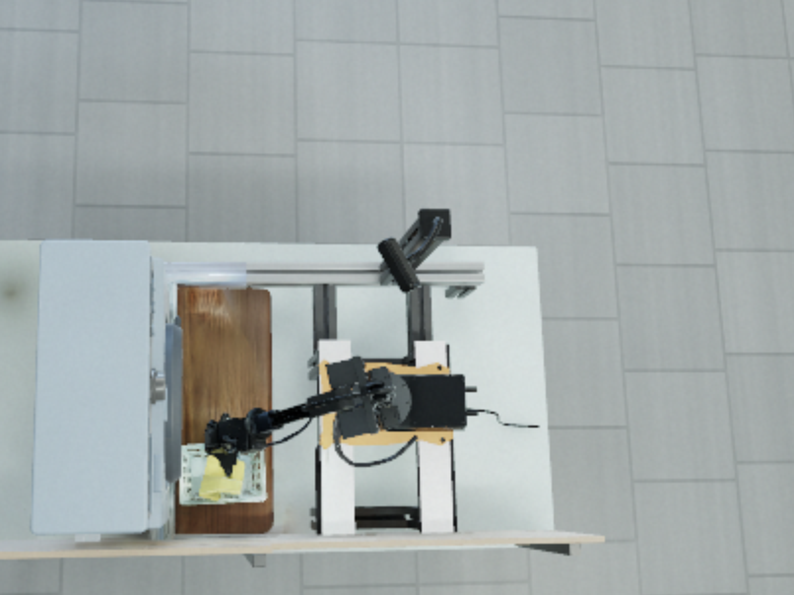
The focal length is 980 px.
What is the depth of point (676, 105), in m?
2.934
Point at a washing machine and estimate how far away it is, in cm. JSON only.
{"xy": [85, 471], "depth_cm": 123.1}
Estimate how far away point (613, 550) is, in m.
2.644
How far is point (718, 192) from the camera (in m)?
2.892
